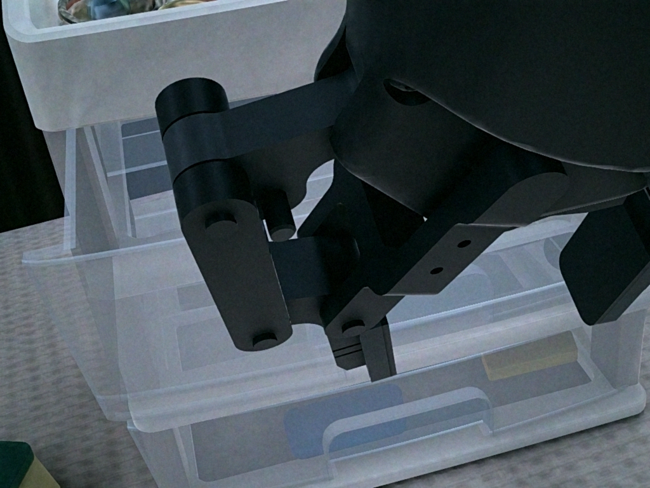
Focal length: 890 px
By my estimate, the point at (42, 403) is forty-four centimetres from the camera.
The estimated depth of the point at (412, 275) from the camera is sixteen centimetres.
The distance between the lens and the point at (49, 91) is twenty-six centimetres.
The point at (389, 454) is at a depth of thirty-seven centimetres.
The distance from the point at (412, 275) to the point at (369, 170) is three centimetres.
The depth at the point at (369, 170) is fourteen centimetres.
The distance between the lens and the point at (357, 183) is seventeen centimetres.
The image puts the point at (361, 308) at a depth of eighteen centimetres.
